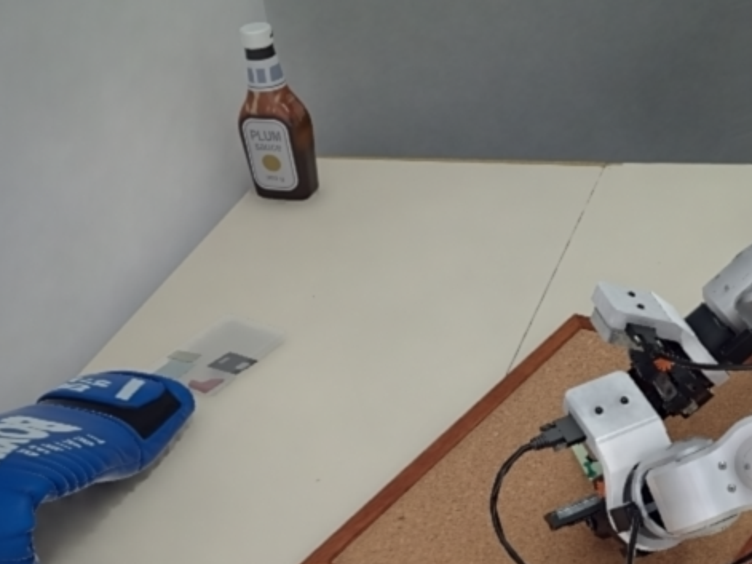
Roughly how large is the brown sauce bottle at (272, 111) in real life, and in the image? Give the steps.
True span: about 17.0 cm
Endpoints: (261, 48), (288, 201)
Span in the image = sqrt((288 - 261)^2 + (201 - 48)^2) = 155 px
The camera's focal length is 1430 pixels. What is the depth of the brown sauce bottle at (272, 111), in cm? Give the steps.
Distance from the camera = focal length * true span / span in the image = 1430 * 17.0 / 155 = 156.8 cm
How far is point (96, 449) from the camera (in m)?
1.086
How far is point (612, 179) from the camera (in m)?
1.575
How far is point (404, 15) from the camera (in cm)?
176.7
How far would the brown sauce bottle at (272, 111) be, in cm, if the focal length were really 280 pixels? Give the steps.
Distance from the camera = focal length * true span / span in the image = 280 * 17.0 / 155 = 30.7 cm
